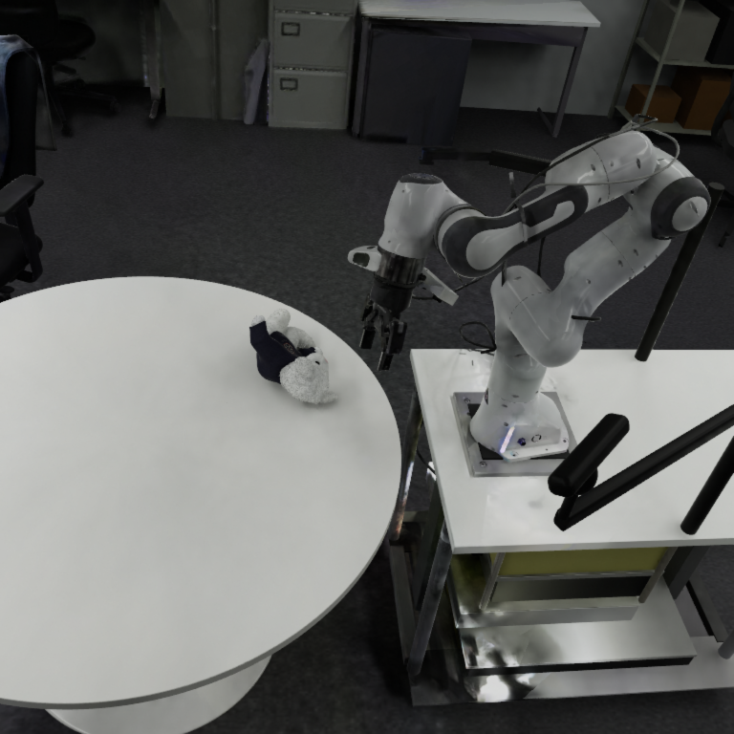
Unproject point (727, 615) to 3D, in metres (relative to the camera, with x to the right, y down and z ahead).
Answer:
(1.100, 0.759, 2.384)

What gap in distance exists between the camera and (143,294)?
2.093m

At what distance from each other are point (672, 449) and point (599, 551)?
27.80 inches

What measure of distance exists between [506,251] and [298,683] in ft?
4.514

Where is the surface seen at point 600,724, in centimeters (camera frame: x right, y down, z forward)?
(62.3, 95.5, 208.6)

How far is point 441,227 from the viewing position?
130.8cm

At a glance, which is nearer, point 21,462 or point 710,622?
point 21,462

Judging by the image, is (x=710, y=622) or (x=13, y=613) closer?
(x=13, y=613)

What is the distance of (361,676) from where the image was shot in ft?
6.949

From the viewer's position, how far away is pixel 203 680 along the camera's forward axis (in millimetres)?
1321

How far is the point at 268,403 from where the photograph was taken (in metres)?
1.832

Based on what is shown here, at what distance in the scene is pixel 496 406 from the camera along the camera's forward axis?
1667 mm

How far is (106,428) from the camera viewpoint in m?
1.721

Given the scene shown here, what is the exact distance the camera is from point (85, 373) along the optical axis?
1845mm

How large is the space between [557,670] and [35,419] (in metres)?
1.463

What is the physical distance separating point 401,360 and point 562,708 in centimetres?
144.6

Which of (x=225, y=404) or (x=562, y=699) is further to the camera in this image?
(x=562, y=699)
